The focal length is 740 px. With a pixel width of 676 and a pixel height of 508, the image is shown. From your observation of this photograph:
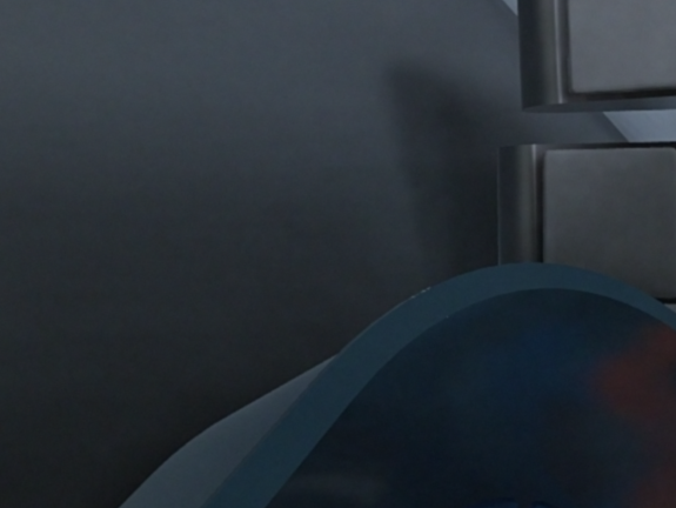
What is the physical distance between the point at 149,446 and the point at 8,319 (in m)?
0.028

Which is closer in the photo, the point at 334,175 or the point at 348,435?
the point at 348,435

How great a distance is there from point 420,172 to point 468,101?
30 millimetres

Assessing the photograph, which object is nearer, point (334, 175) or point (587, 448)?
point (587, 448)

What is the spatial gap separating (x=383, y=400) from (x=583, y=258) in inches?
1.71

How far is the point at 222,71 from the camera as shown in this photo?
144 millimetres

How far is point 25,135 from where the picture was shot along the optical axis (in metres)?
0.120

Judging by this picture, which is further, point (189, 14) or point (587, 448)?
point (189, 14)

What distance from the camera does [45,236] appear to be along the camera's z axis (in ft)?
0.383

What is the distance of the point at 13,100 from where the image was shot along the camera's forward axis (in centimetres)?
12.0

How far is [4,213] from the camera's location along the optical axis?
115 mm

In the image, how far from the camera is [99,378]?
115 millimetres

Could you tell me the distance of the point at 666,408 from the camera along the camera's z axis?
99mm

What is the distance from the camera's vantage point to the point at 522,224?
13.4 cm

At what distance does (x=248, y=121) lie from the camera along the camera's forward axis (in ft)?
0.472

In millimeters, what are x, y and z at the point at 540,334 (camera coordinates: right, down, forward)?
(25, 10, 93)

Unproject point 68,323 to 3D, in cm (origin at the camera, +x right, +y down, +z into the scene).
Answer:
(-4.0, 1.0, 11.5)

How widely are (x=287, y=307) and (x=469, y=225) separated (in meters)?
0.053

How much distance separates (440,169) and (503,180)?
3.2cm

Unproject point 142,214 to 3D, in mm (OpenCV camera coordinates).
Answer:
(-32, -7, 126)

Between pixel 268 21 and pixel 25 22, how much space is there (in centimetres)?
4.9
